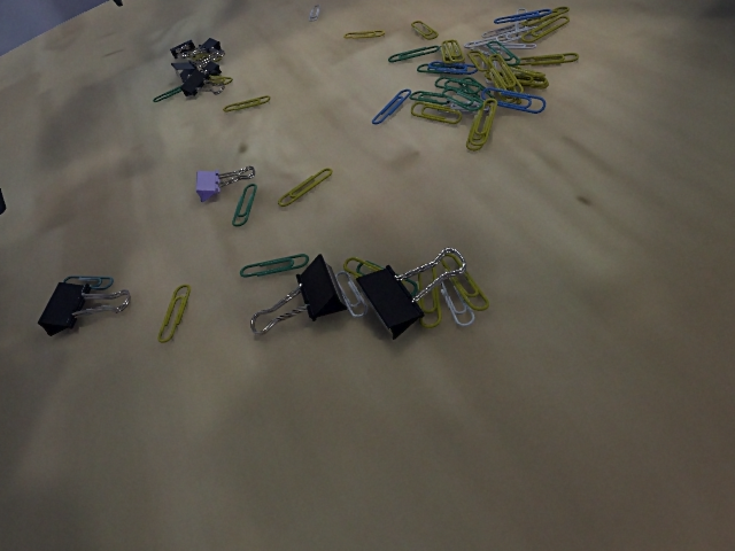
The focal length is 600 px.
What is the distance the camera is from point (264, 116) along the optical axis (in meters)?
0.374

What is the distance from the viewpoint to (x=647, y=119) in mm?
267

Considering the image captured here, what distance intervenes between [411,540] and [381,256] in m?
0.119

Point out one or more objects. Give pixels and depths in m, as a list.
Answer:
- black binder clip [62, 301]: 0.285 m

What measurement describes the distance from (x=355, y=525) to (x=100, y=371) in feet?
0.459

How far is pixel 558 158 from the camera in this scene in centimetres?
26.6

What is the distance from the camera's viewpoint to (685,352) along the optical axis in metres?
0.186

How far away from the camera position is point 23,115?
19.58 inches

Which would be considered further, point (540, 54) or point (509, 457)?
point (540, 54)

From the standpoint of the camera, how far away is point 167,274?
290mm

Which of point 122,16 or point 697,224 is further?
point 122,16

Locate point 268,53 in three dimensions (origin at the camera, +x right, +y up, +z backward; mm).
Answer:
(-73, 164, -441)

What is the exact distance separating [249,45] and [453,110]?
225mm

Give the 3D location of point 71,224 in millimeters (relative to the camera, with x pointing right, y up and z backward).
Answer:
(-173, 30, -350)

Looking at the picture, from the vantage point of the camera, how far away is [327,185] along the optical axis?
30.3cm

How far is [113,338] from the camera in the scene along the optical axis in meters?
0.269

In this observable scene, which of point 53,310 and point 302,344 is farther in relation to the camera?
point 53,310

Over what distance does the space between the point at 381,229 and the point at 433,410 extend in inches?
3.84
